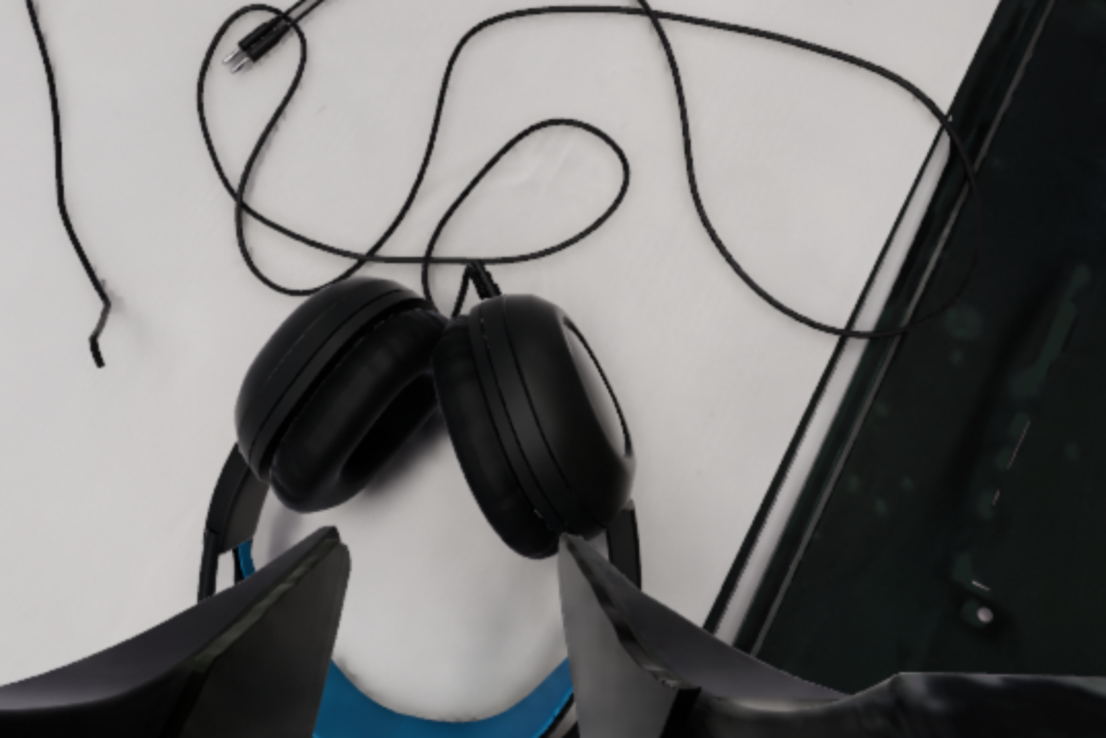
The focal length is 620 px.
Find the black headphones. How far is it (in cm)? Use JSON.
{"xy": [319, 397], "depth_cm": 22.1}
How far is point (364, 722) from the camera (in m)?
0.264
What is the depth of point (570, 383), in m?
0.215
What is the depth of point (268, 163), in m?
0.352
